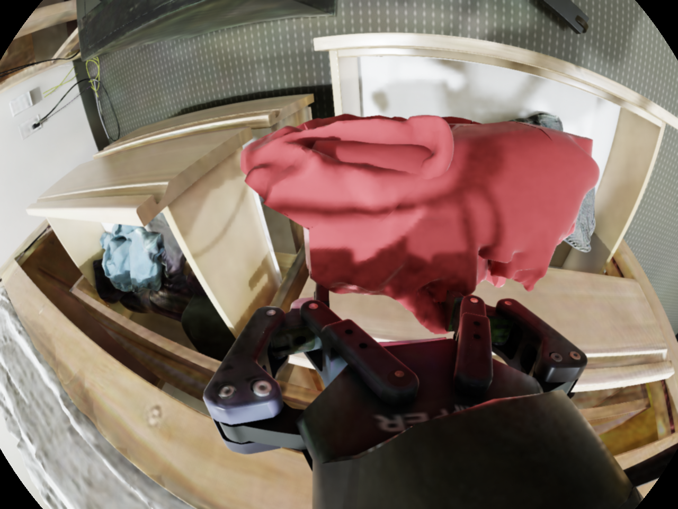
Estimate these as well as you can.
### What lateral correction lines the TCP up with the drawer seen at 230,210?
Left: 15.8 centimetres.

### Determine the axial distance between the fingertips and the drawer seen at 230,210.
17.6 centimetres.

